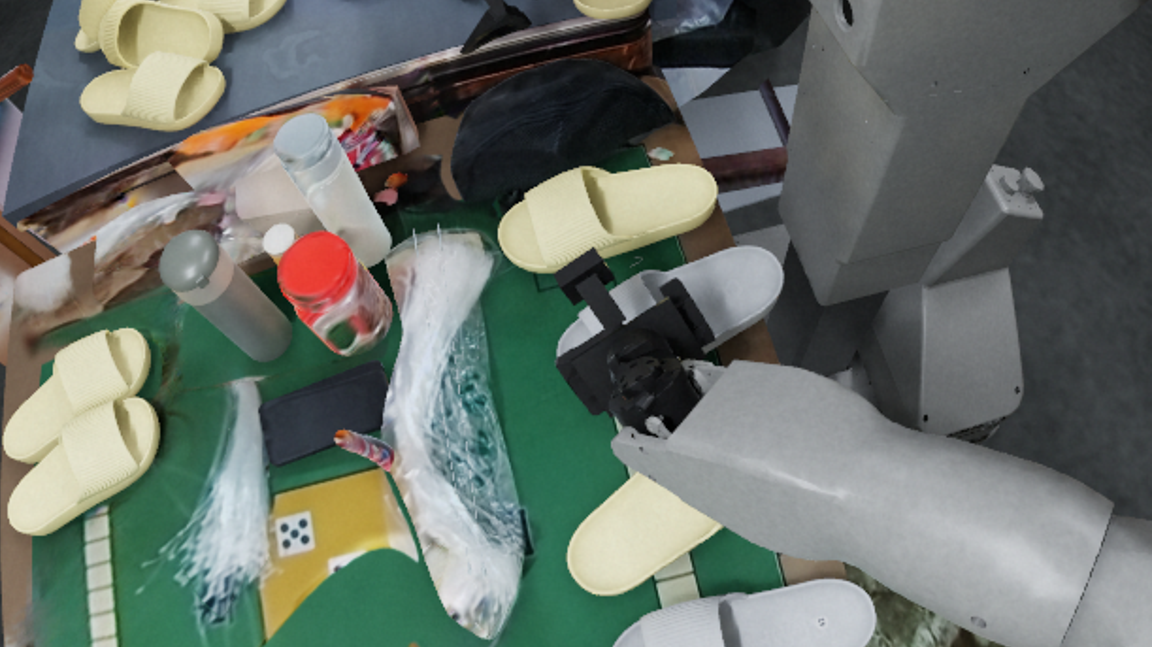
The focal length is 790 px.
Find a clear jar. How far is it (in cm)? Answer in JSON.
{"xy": [362, 317], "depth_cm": 83.3}
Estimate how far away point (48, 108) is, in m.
1.009
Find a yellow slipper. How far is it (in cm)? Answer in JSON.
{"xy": [658, 197], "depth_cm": 86.5}
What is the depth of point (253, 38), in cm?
96.0
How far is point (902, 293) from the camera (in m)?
1.109
